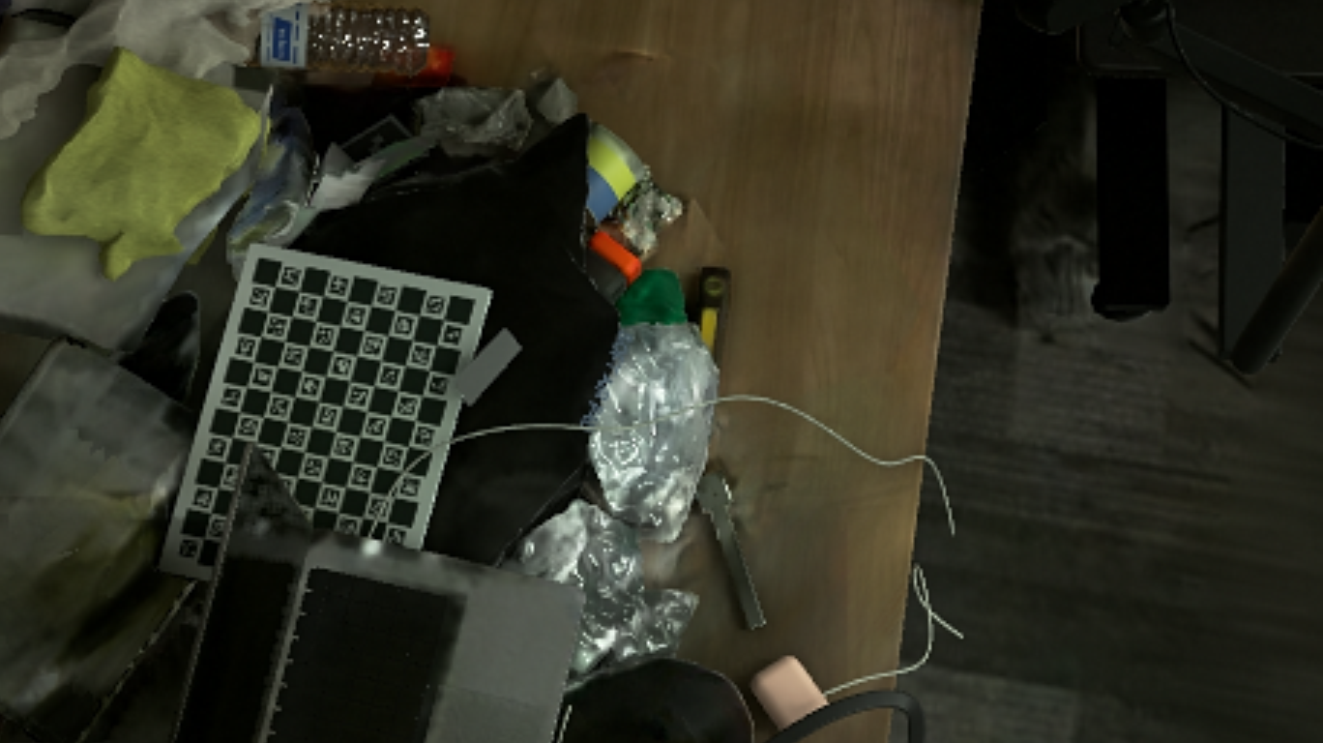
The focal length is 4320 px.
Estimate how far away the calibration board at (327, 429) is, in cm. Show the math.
Real size ≈ 20.4 cm
Edges: (206, 396), (443, 462)
Apparent size = √((443 - 206)² + (462 - 396)²) = 246 px
Depth = focal length × real size / apparent size = 4320 × 20.4 / 246 = 358.2 cm
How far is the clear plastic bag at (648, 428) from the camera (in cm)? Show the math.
Real size ≈ 17.9 cm
Edges: (630, 527), (667, 325)
Apparent size = √((667 - 630)² + (527 - 325)²) = 205 px
Depth = focal length × real size / apparent size = 4320 × 17.9 / 205 = 377.2 cm
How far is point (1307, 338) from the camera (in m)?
4.42
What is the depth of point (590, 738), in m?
3.47
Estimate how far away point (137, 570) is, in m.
3.48
